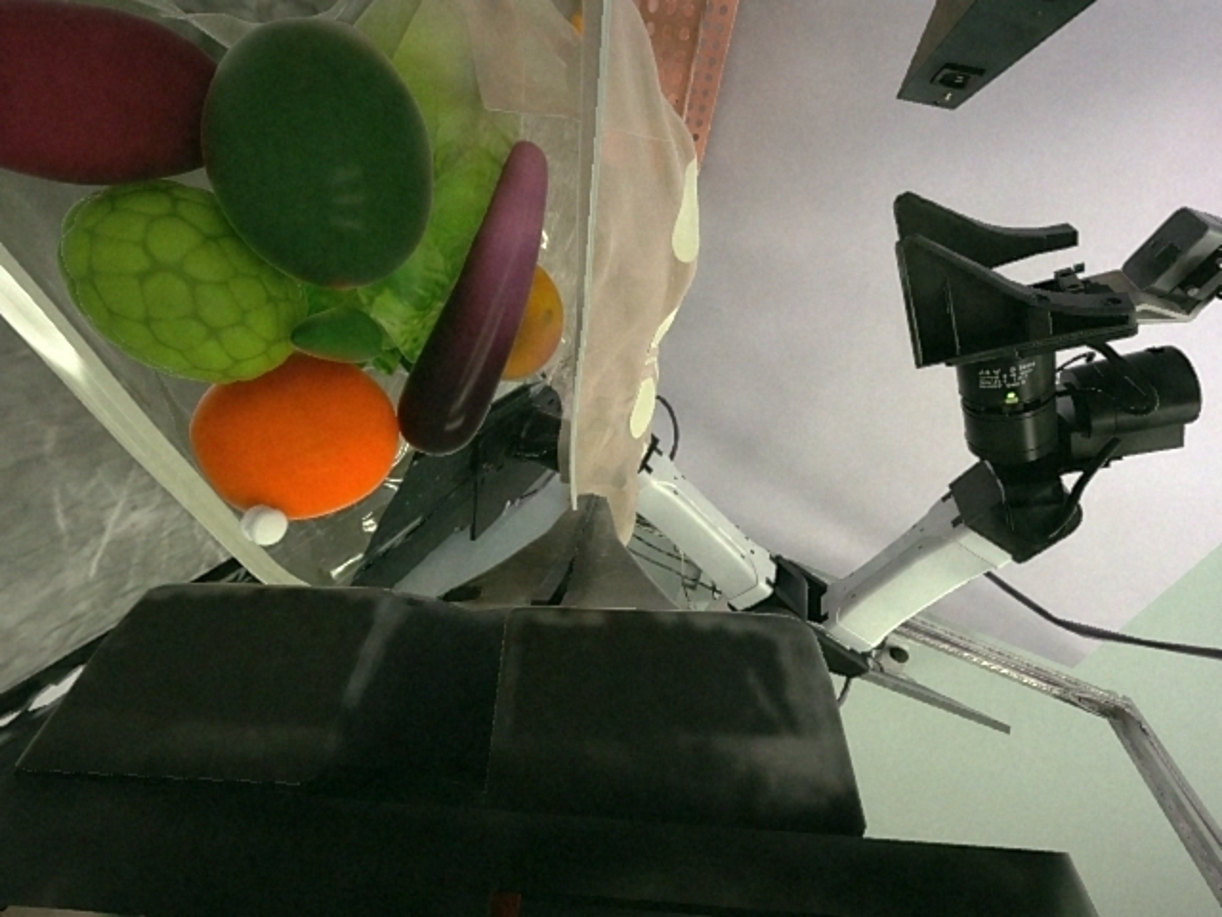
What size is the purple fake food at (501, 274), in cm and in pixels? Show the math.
Real size ≈ 14.7 cm
Opposite edges: (421, 452), (547, 174)
Size in the image = √((547 - 421)² + (452 - 174)²) = 305 px
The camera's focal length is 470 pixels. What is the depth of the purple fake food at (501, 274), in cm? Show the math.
Depth = focal length · real size / size in the image = 470 · 14.7 / 305 = 22.7 cm
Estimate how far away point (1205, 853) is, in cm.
55.0
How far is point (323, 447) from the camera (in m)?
0.192
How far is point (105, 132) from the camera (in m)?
0.128
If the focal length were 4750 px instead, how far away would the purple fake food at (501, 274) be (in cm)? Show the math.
Depth = focal length · real size / size in the image = 4750 · 14.7 / 305 = 228.9 cm
